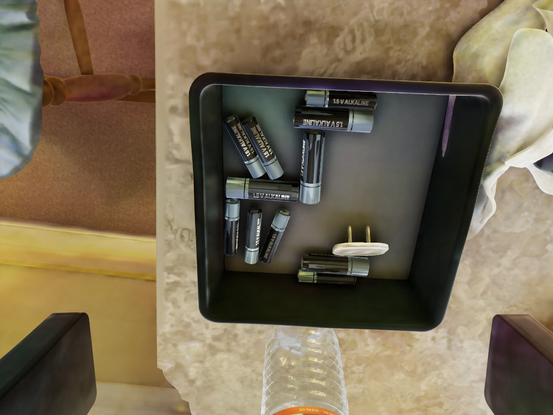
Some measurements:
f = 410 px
Query: What's the depth to pixel (42, 363), in centimeters?
Result: Approximately 6.9 cm.
Query: What's the depth to the black battery at (316, 137), in centimeters?
Result: Approximately 26.1 cm.
Query: What's the depth to the rocking chair at (94, 92), in centimeters?
Result: Approximately 55.5 cm.
Query: What's the depth to pixel (338, 65), in centimeters?
Result: Approximately 26.2 cm.
Query: What's the depth to pixel (134, 107), in centimeters?
Result: Approximately 85.5 cm.
Query: What's the depth to pixel (35, 183), in centimeters?
Result: Approximately 93.7 cm.
Query: does pixel (489, 403) sit closer to the lens than pixel (309, 225) does
(yes/no)
Result: Yes.
Query: Are the camera and pixel (494, 154) separated by more than 17 cm? (yes/no)
Result: Yes.
